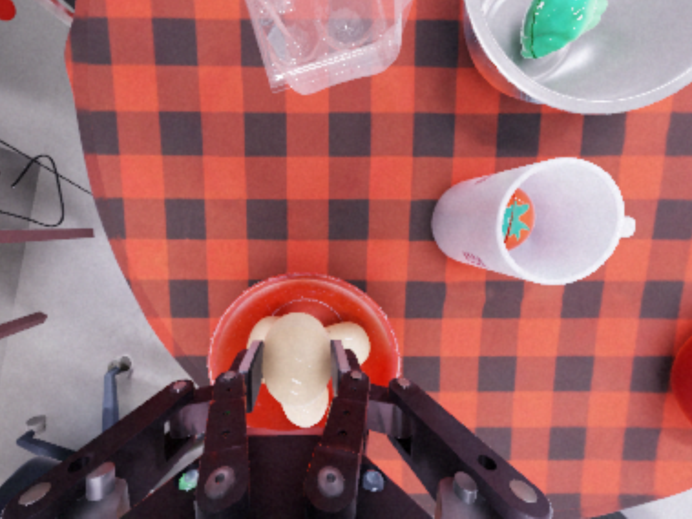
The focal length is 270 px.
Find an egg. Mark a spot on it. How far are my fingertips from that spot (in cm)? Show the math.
Where the fingertips would meet: pixel (297, 355), depth ≈ 16.8 cm
Egg: pixel (307, 338), depth ≈ 15.4 cm
Ahead = object depth − fingertip depth = 15.4 − 16.8 = -1.4 cm
Right of the fingertips ≈ 0.7 cm
Down from the fingertips ≈ -1.4 cm
Distance = √(ahead² + right² + down²) = √((-1.4)² + 0.7² + (-1.4)²) = 2.1 cm
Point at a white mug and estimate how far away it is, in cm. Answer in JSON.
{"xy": [574, 233], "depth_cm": 20.2}
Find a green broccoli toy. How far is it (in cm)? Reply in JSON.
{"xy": [555, 11], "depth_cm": 21.0}
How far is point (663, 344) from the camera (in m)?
0.284
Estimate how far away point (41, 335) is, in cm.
105.7
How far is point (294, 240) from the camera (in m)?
0.272
